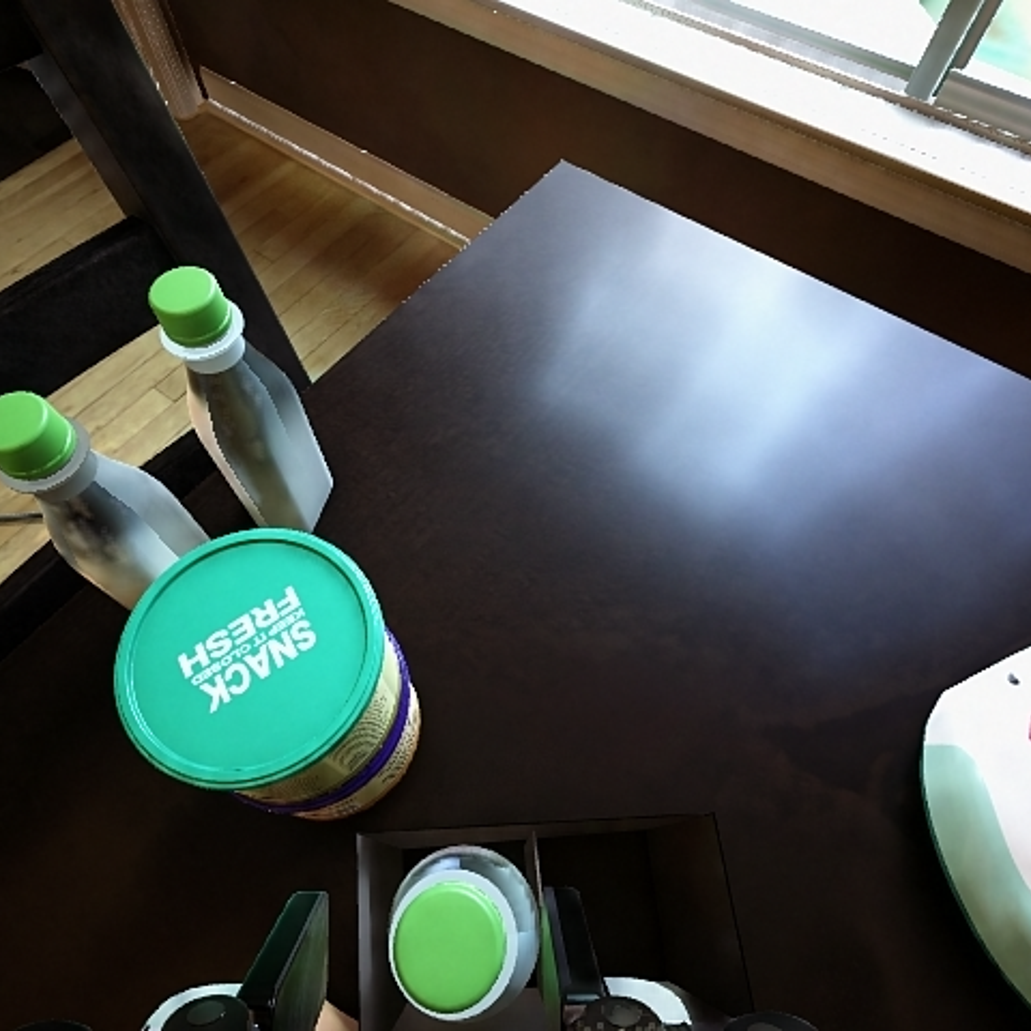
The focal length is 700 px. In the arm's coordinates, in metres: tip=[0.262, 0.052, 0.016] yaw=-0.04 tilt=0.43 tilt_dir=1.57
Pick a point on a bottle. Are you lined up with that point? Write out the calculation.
Bottle: at (471, 909)
Spot straight below the gripper: (442, 930)
Error right in the image: about 0.007 m
Error up in the image: about 0.003 m
Image right, in the arm's axes = (cos(yaw), sin(yaw)) = (cos(-0.04), sin(-0.04)) = (0.999, -0.040)
Image up, in the arm's axes = (-sin(yaw), cos(yaw)) = (0.040, 0.999)
Move = error right * image right + error up * image up = 0.007 * (0.999, -0.040) + 0.003 * (0.040, 0.999) = (0.007, 0.003) m
Goal = tip + move = (0.262, 0.052) + (0.007, 0.003) = (0.269, 0.055) m
Distance to move = sqrt(0.007^2 + 0.003^2) = 0.008 m
Lined up (within 0.02 m)? 0.008 < 0.02, so yes
